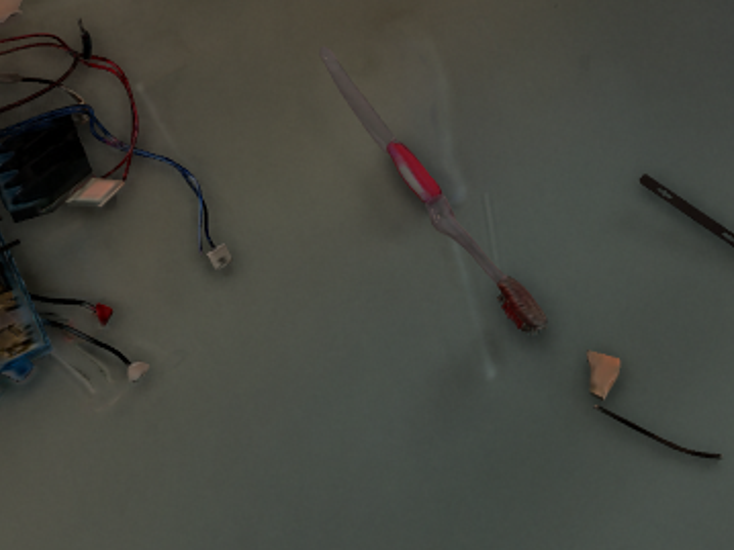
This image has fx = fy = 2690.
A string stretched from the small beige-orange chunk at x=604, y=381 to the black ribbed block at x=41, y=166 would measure 31 cm.
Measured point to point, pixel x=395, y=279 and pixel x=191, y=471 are 14 cm apart.
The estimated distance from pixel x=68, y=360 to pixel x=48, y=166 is 11 cm.
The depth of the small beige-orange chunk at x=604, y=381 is 132 cm.
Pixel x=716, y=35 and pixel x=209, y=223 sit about 28 cm from each other.
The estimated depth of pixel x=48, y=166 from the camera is 139 cm.
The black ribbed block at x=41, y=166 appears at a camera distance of 139 cm.
